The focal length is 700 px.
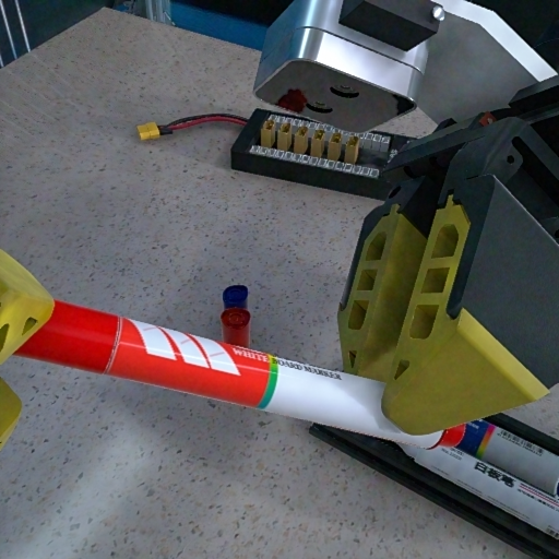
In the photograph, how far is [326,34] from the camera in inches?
7.51

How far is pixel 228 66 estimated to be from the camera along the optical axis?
2.258 ft

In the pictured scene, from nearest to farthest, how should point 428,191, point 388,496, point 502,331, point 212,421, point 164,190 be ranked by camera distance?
point 502,331, point 428,191, point 388,496, point 212,421, point 164,190

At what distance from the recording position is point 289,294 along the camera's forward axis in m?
0.470

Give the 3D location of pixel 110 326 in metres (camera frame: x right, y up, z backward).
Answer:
(-0.042, -0.012, -0.173)

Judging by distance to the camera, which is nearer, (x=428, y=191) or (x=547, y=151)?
(x=547, y=151)

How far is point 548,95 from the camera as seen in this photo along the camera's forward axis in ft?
0.632

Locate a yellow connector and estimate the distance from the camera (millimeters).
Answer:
[147, 132], 588 millimeters

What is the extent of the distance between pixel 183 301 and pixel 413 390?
0.955 feet

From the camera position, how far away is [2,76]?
2.167 ft

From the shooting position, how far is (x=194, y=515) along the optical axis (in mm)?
357

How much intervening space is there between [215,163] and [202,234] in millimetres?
88

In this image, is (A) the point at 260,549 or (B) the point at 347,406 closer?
(B) the point at 347,406

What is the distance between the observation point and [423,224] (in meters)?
0.226

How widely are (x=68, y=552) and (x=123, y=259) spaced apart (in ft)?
0.685

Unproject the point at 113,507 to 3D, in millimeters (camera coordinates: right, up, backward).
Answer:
(-85, -117, -359)

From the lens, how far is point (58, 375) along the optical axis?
1.369 feet

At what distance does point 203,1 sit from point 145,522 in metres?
0.619
